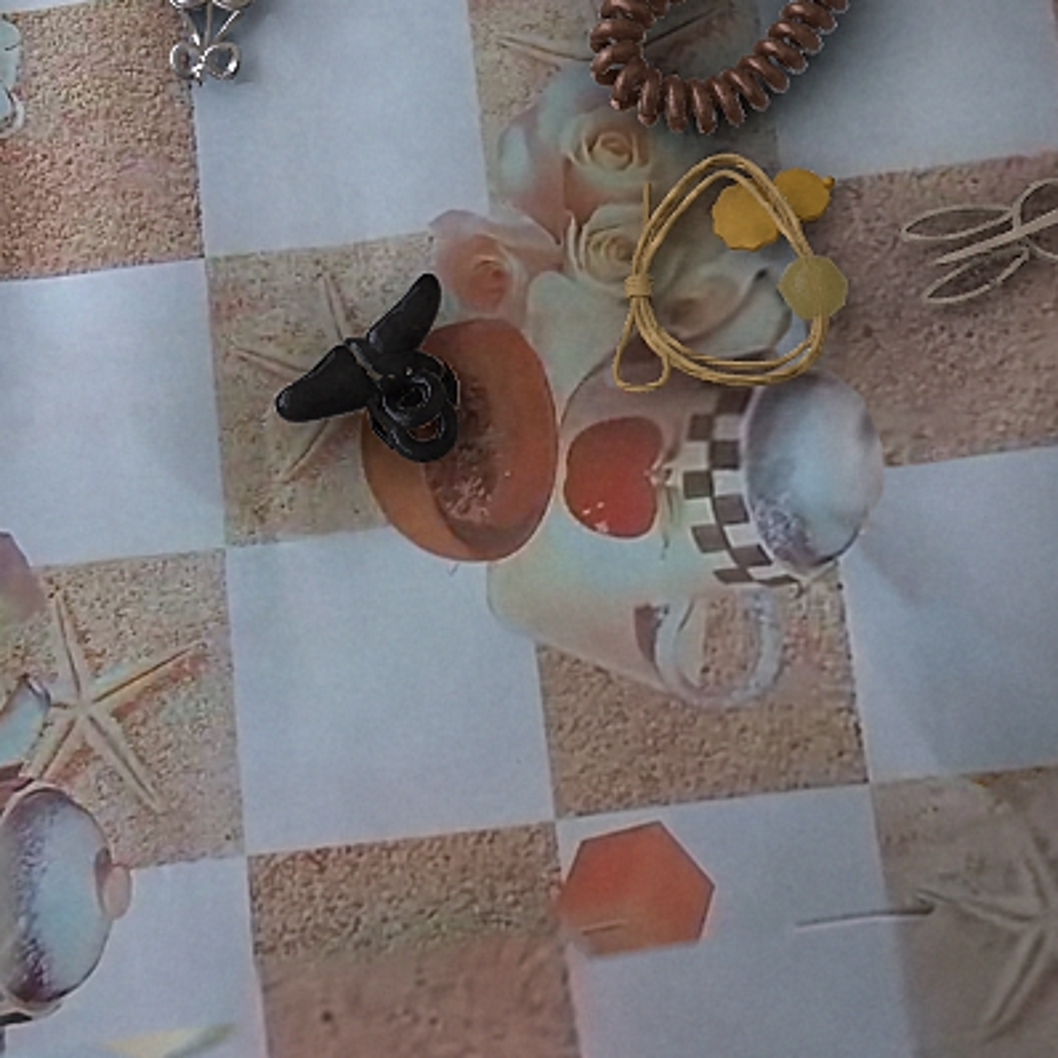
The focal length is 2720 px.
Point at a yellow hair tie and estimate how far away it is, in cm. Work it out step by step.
Location: (782, 208)
Edge pixels: (633, 264), (845, 298)
Size in pixels = √((845 - 633)² + (298 - 264)²) = 215 px
Physical size ≈ 4.8 cm
Depth = focal length · physical size / size in pixels = 2720 · 4.8 / 215 = 60.7 cm
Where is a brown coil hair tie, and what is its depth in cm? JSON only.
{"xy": [647, 97], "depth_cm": 59.6}
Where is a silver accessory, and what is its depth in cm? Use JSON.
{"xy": [243, 1], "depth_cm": 62.5}
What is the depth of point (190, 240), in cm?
61.2
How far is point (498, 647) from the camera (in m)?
0.58
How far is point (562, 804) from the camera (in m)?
0.57
